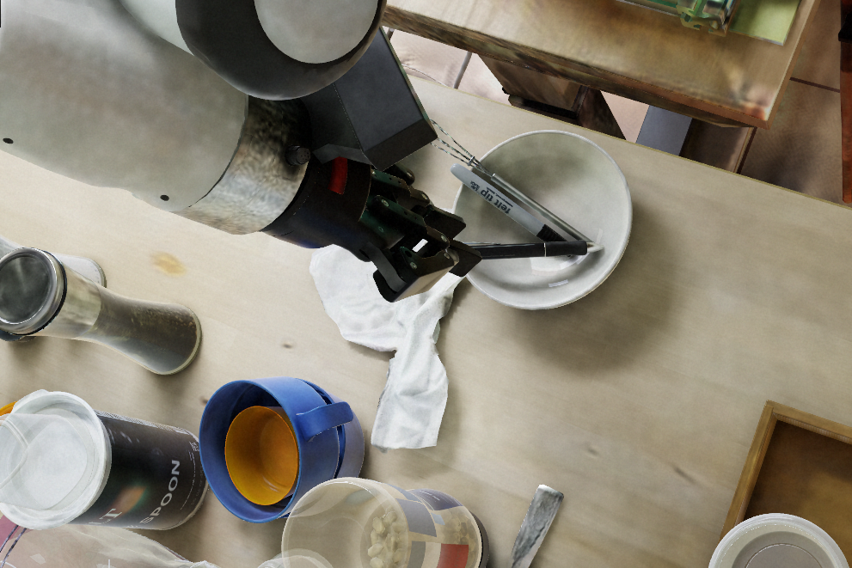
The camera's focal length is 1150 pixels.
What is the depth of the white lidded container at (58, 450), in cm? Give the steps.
Real span ≈ 7.7 cm
Opposite edges: (49, 407), (49, 517)
Span in pixels = 517 − 407 = 110 px
Distance = focal length × real span / span in pixels = 1150 × 7.7 / 110 = 80.5 cm
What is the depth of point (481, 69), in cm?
201.2
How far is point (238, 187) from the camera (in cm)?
60.5
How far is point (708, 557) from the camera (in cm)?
83.1
